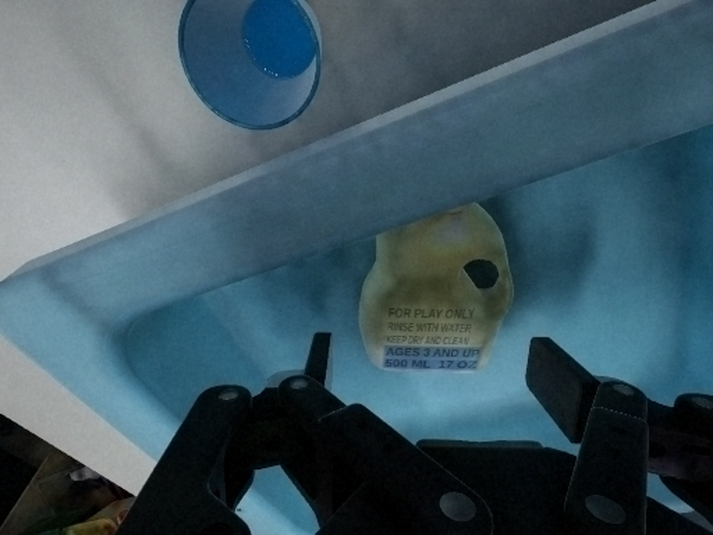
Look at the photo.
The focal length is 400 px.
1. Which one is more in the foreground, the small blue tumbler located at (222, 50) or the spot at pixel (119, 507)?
small blue tumbler located at (222, 50)
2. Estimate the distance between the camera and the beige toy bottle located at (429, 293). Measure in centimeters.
15
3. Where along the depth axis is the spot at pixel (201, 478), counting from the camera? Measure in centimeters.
8
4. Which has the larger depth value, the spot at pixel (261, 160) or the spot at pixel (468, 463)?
spot at pixel (261, 160)
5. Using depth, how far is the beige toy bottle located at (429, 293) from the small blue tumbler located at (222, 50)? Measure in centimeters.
11
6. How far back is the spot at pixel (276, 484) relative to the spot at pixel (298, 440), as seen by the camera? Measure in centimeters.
8
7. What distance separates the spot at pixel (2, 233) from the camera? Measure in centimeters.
22
